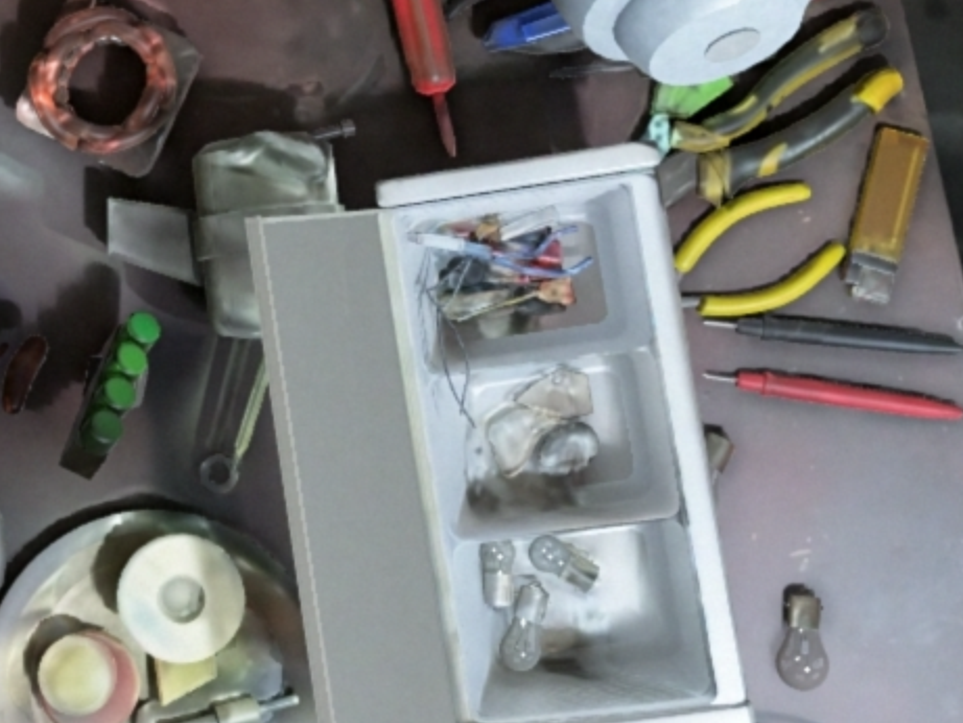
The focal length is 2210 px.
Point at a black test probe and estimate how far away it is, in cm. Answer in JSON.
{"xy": [826, 335], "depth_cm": 109.7}
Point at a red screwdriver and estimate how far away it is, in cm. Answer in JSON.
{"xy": [414, 21], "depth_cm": 111.9}
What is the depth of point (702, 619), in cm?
100.4
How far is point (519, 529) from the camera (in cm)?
105.3
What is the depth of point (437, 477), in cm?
104.6
